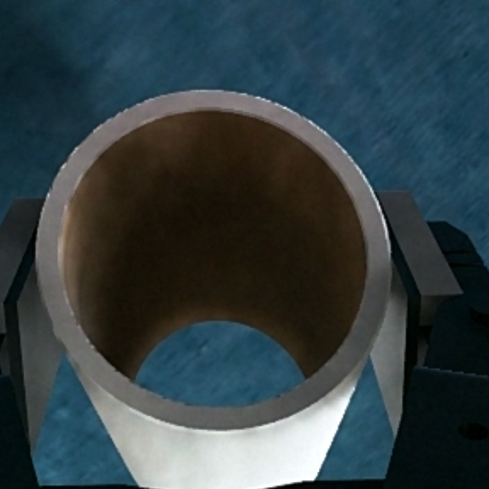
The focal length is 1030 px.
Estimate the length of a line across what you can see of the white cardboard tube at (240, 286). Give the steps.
True size: about 4.4 cm
Edges: (49, 321), (390, 260)
Size in pixels = sqrt((390 - 49)^2 + (321 - 260)^2) = 346 px
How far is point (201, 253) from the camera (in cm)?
19.1
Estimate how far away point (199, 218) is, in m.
0.175
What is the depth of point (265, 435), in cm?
12.6
